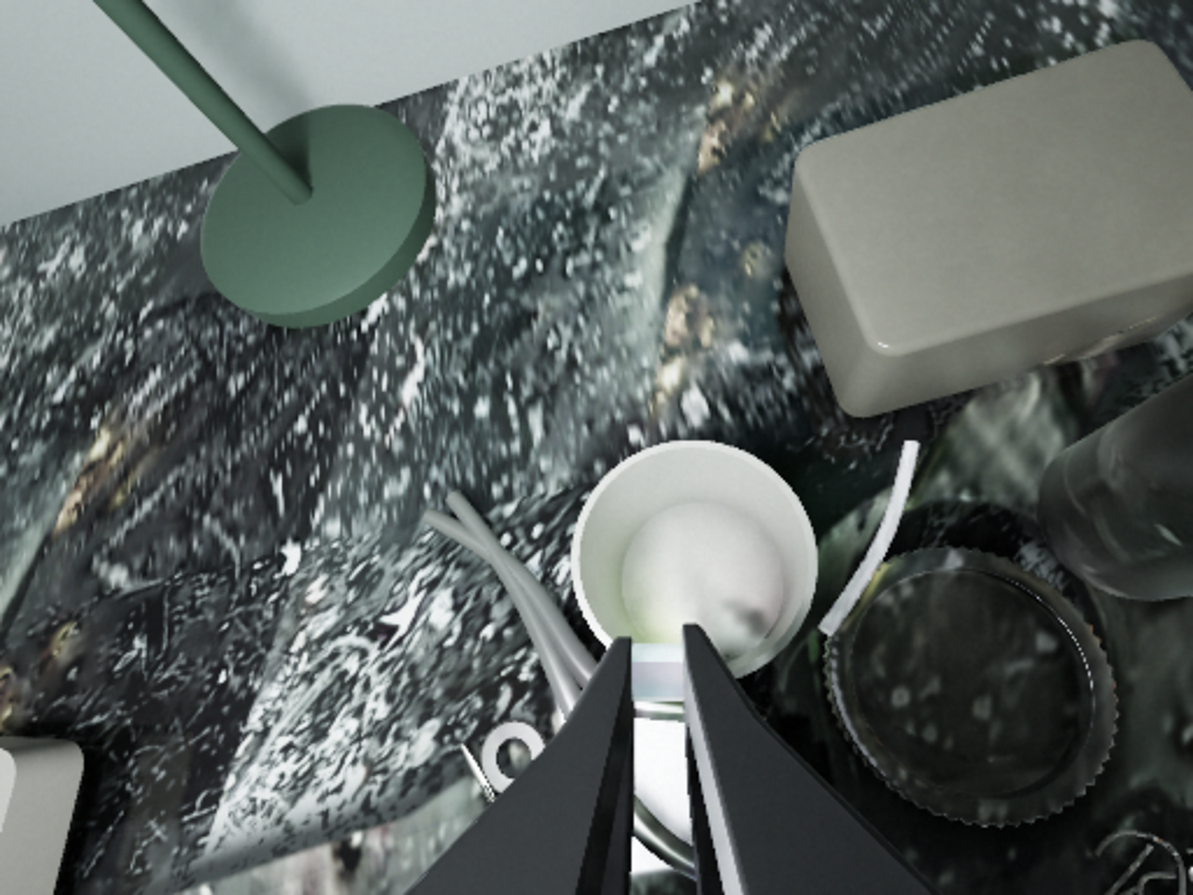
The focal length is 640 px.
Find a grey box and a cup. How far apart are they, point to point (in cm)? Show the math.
Grey box: pixel (933, 299), depth: about 17.1 cm
Cup: pixel (760, 565), depth: about 20.5 cm
Gap in the image plane: about 8.6 cm
Depth gap = 20.5 - 17.1 = 3.4 cm
Distance = sqrt(gap in the image plane^2 + depth gap^2) = sqrt(8.6^2 + 3.4^2) = 9.2 cm
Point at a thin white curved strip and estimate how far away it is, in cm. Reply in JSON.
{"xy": [905, 467], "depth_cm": 20.1}
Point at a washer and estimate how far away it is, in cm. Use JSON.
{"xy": [516, 730], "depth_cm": 20.5}
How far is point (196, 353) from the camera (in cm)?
28.4
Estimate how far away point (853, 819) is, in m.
0.058
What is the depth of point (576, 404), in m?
0.239
